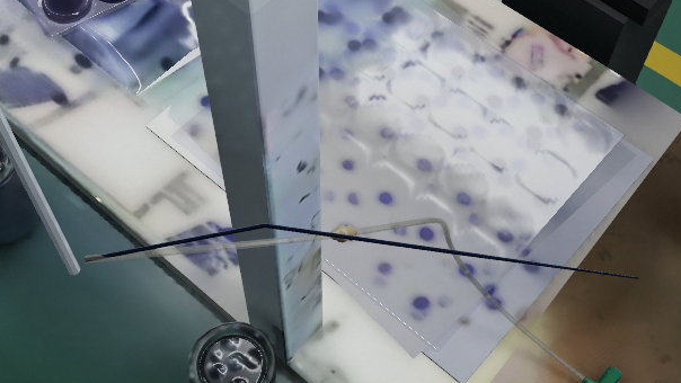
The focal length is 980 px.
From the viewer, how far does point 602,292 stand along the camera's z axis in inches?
33.10

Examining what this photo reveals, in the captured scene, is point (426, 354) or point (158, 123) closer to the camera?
point (426, 354)

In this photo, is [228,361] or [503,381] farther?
[503,381]

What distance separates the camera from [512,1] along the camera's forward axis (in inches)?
42.80

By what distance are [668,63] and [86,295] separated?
141.6 centimetres

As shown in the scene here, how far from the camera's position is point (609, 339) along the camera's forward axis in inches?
32.28

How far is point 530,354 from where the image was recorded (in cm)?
81.3

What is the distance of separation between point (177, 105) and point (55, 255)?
0.178 meters

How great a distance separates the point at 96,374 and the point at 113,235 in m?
0.129

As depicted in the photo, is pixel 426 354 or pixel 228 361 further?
pixel 426 354

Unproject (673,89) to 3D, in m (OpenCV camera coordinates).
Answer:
(0.642, -0.197, 1.896)

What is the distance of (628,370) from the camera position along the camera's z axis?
0.807 meters

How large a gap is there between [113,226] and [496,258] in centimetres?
48.7

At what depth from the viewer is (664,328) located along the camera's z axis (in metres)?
0.825

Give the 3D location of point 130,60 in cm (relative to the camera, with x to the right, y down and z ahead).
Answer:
(-20.2, -12.6, 94.1)

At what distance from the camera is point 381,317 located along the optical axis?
0.822 meters

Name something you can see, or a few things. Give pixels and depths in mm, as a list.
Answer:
- dark cylinder (237,373): 726 mm
- transparent sheet (584,217): 873 mm
- hose (300,238): 520 mm

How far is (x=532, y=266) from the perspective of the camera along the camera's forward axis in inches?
33.45
